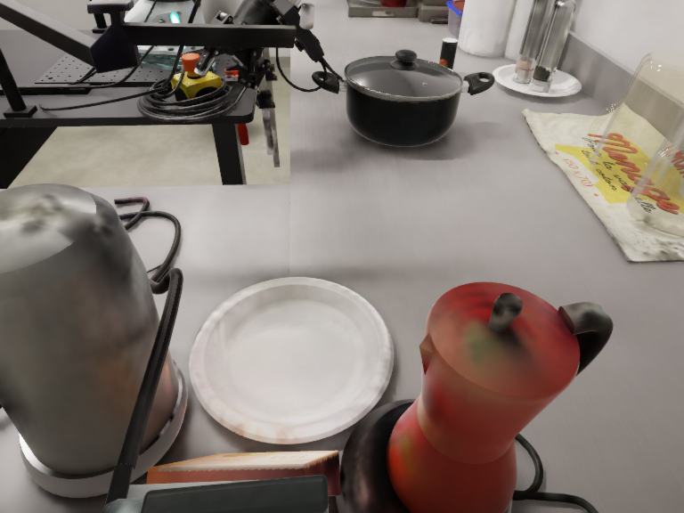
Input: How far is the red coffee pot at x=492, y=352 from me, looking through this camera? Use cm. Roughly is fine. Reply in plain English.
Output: It's roughly 28 cm from the lens.
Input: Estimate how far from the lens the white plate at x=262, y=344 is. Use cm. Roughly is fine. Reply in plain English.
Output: It's about 56 cm away.
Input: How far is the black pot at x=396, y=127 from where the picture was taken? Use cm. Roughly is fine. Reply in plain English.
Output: About 91 cm.
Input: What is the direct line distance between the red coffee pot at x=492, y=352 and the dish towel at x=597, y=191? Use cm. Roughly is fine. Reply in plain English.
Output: 70 cm
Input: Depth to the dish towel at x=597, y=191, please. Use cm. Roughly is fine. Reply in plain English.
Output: About 84 cm.
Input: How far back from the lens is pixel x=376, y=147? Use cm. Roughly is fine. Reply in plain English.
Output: 96 cm or so.
